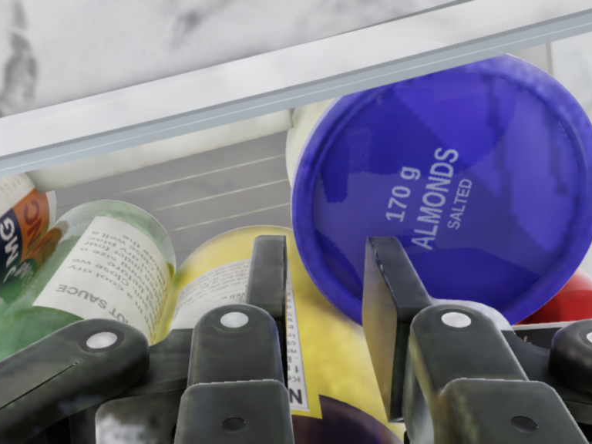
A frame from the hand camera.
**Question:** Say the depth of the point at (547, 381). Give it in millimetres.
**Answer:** approx. 87 millimetres

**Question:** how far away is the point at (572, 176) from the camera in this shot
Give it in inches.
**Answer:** approx. 6.9 inches

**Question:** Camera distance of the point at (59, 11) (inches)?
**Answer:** approx. 8.6 inches

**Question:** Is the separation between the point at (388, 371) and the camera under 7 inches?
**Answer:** yep

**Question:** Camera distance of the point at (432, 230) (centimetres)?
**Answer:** approx. 18.0 centimetres

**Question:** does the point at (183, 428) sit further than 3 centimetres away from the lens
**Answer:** yep

